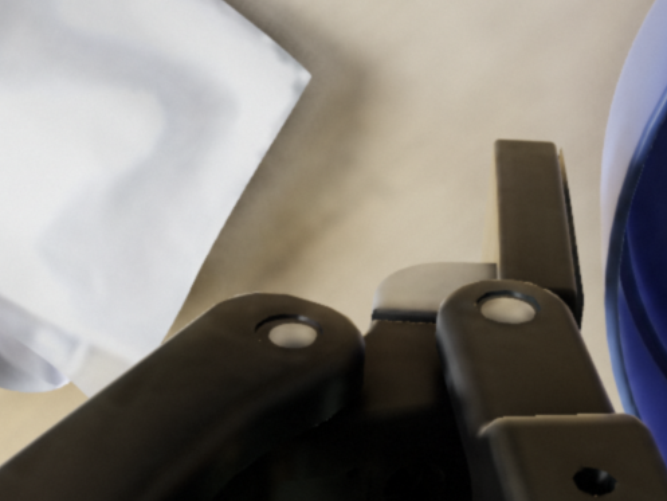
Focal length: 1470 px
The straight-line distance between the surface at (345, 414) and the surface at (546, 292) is 2 centimetres.
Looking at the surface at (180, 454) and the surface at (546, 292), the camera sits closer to the surface at (180, 454).
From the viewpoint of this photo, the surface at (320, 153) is 22 centimetres away.
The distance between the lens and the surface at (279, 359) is 12 centimetres.
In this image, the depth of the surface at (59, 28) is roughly 20 centimetres.
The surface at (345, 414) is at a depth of 12 centimetres.
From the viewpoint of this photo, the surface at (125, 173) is 20 centimetres away.
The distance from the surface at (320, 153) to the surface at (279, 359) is 11 centimetres.
